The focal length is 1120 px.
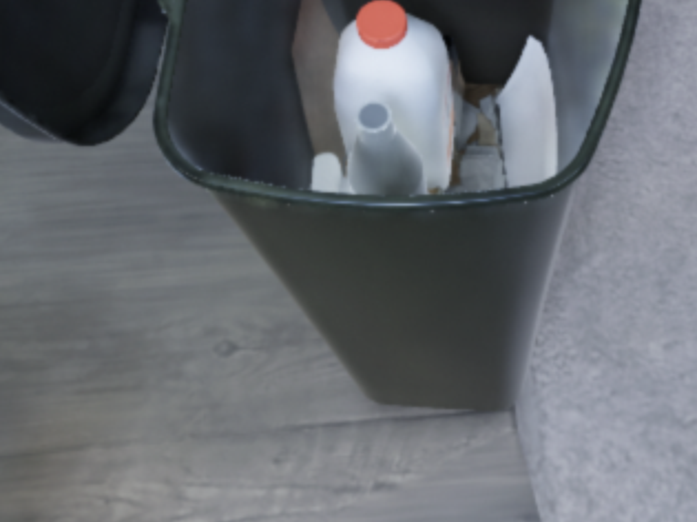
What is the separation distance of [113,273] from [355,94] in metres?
0.410

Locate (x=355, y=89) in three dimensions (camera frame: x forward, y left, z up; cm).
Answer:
(91.8, -0.7, 13.9)

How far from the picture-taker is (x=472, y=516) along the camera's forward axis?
1096 mm

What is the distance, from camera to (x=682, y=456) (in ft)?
3.606

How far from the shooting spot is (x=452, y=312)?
31.31 inches

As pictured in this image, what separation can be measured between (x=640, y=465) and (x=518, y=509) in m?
0.130

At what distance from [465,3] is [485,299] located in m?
0.380

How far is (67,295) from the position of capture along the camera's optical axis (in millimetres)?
1206

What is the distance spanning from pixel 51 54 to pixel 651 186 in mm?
786

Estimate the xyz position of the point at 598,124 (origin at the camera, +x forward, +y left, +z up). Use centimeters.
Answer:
(58.4, -13.3, 7.2)

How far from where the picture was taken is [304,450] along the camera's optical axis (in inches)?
44.50

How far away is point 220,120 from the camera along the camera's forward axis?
0.707 meters

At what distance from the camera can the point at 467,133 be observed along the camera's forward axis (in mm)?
1127

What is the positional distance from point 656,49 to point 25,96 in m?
0.891

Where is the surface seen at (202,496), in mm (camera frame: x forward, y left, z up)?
(1119, 137, -227)

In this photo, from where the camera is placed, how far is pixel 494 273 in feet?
2.337

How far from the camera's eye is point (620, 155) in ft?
4.035
